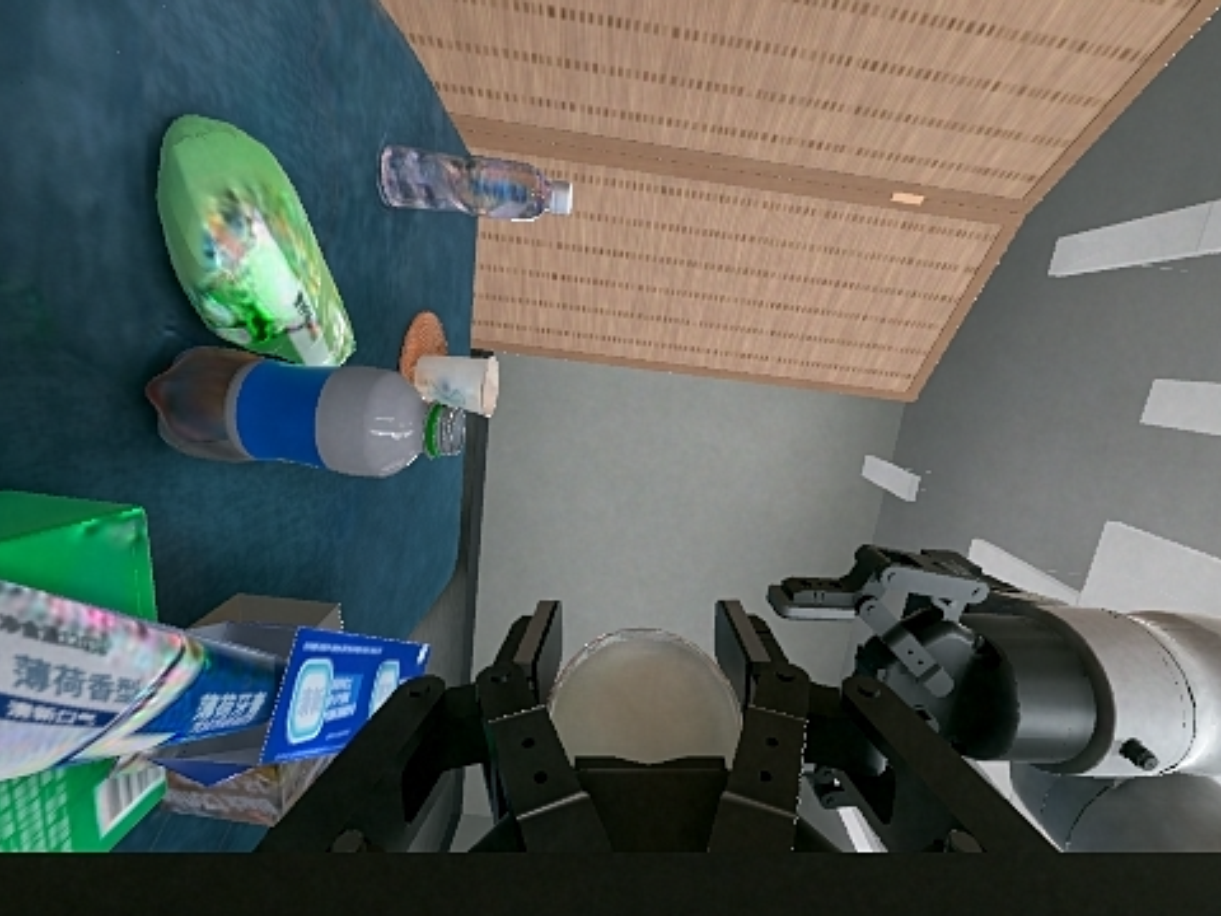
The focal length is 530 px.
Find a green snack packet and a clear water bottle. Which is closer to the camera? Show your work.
Green snack packet: pixel (248, 298), depth ≈ 27.6 cm
Clear water bottle: pixel (484, 189), depth ≈ 48.1 cm
Comparison: 27.6 < 48.1
Answer: green snack packet
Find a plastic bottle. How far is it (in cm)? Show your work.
Pixel: (270, 423)
Endpoints: (299, 462), (310, 366)
Apparent size = √((310 − 299)² + (462 − 366)²) = 97 px
Actual size ≈ 5.1 cm
Depth = focal length × actual size / apparent size = 530 × 5.1 / 97 = 27.9 cm
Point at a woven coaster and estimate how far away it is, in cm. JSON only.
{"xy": [428, 337], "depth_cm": 63.0}
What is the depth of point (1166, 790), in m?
0.294
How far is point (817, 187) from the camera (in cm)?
98.5
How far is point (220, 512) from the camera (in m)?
0.331
